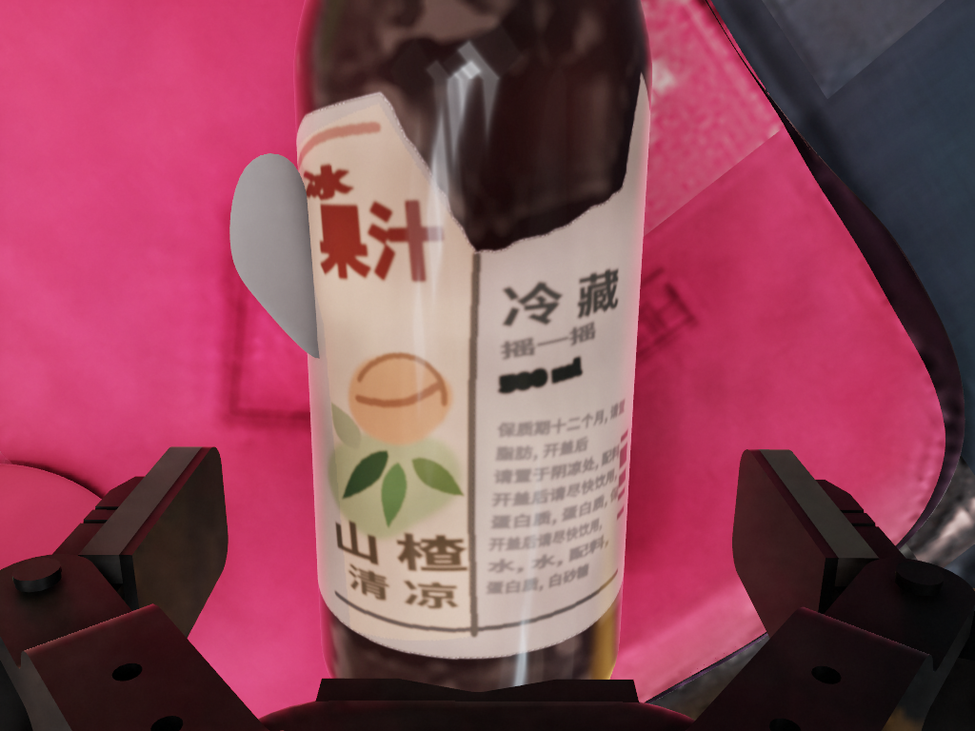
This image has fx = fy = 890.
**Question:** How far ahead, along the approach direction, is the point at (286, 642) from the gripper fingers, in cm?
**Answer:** I'd say 7.2 centimeters.

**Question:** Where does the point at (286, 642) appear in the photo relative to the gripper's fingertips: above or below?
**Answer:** In the photo, the point at (286, 642) is below the gripper's fingertips.

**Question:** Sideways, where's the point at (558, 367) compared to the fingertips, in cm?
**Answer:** I'd say 1.4 centimeters right.

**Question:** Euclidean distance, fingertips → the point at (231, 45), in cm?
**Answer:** The fingertips are 11.7 centimeters from the point at (231, 45).

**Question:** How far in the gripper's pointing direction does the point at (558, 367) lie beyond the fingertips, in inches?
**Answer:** It's 0.3 inches.

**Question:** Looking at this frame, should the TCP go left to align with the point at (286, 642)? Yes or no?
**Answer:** yes

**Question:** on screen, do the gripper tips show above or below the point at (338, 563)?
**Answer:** The gripper tips appear above the point at (338, 563) in the image.

